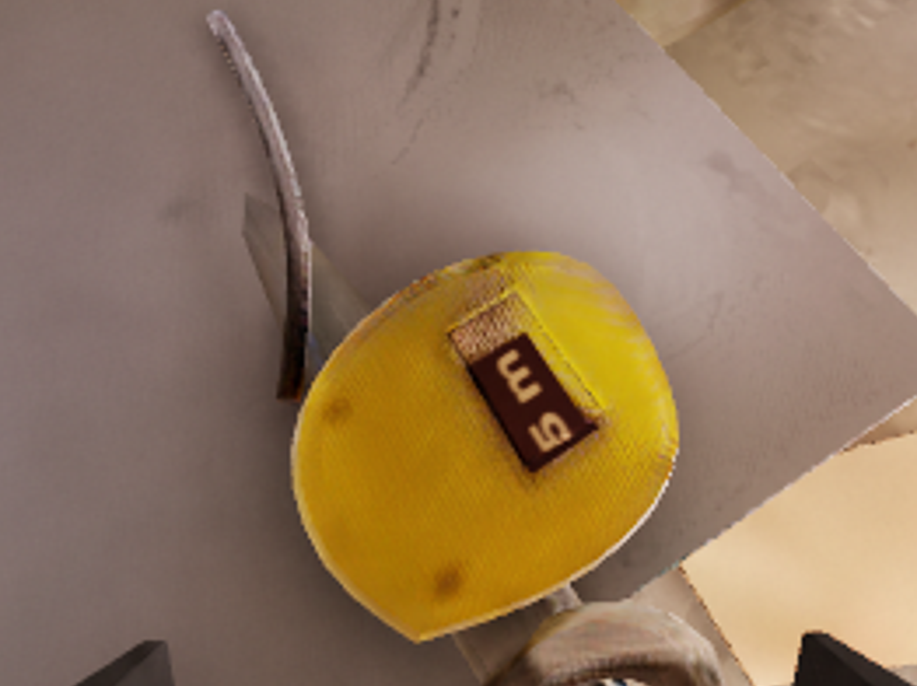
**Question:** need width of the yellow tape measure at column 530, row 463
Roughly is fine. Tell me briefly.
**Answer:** Around 8 centimeters across.

